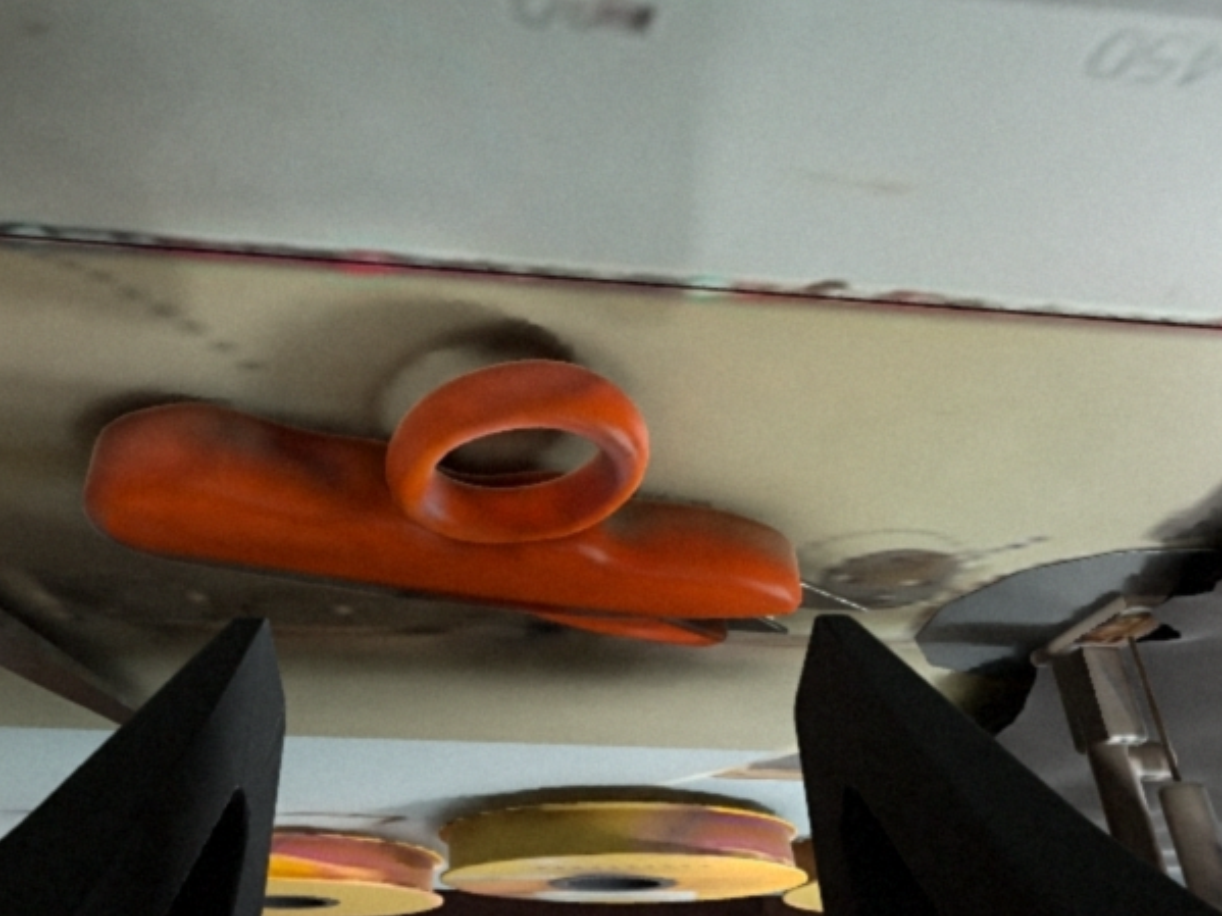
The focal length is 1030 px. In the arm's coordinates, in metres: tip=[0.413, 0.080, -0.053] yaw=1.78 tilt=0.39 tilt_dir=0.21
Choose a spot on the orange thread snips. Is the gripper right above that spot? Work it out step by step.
Orange thread snips: pixel (419, 551)
Going straight down, the gripper lands at: (537, 326)
Offset right in the picture ~ -0.015 m
Offset up in the picture ~ -0.033 m
Picture right, in the arm's axes = (cos(yaw), sin(yaw)) = (cos(1.78), sin(1.78)) = (-0.208, 0.978)
Picture up, in the arm's axes = (-sin(yaw), cos(yaw)) = (-0.978, -0.208)
Move = offset right * picture right + offset up * picture up = -0.015 * (-0.208, 0.978) + (-0.033) * (-0.978, -0.208) = (0.035, -0.008) m
New position = tip + move = (0.413, 0.080) + (0.035, -0.008) = (0.448, 0.072) m
Distance to move = sqrt(0.035**2 + (-0.008)**2) = 0.036 m
Lined up (within 0.02 m)? 0.036 >= 0.02, so no
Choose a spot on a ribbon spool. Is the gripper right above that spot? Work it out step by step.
Ribbon spool: pixel (345, 876)
Going straight down, the gripper lands at: (537, 326)
Offset right in the picture ~ -0.061 m
Offset up in the picture ~ -0.284 m
Picture right, in the arm's axes = (cos(yaw), sin(yaw)) = (cos(1.78), sin(1.78)) = (-0.208, 0.978)
Picture up, in the arm's axes = (-sin(yaw), cos(yaw)) = (-0.978, -0.208)
Move = offset right * picture right + offset up * picture up = -0.061 * (-0.208, 0.978) + (-0.284) * (-0.978, -0.208) = (0.290, -0.001) m
New position = tip + move = (0.413, 0.080) + (0.290, -0.001) = (0.703, 0.079) m
Distance to move = sqrt(0.290**2 + (-0.001)**2) = 0.290 m
Lined up (within 0.02 m)? 0.290 >= 0.02, so no
